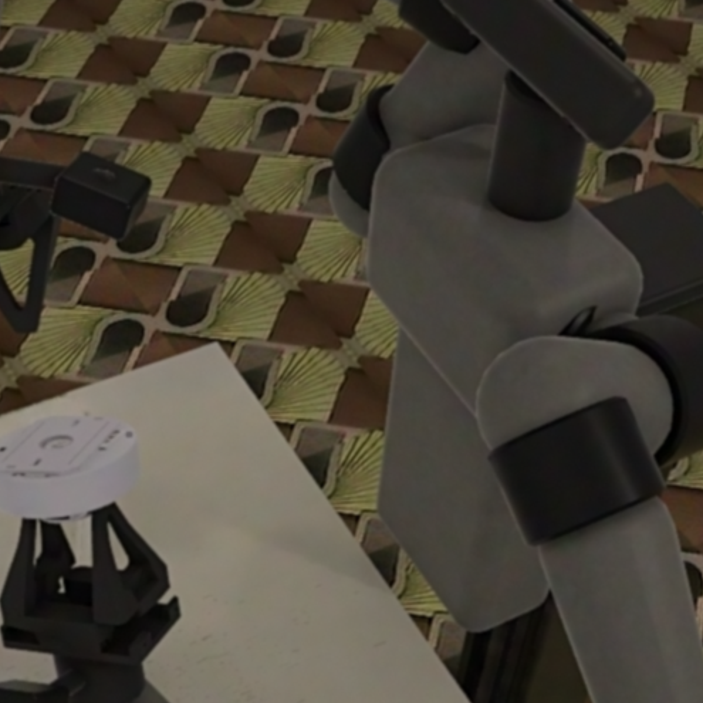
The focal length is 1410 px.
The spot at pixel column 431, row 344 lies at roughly 1009 millimetres from the camera.
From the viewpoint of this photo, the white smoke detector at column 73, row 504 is 815 millimetres away.
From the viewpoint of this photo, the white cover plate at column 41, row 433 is 866 millimetres away.
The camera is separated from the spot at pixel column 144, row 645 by 857 millimetres.
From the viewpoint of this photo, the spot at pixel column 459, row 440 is 1086 millimetres away.
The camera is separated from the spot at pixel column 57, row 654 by 869 millimetres.
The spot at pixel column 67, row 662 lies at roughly 875 millimetres from the camera.
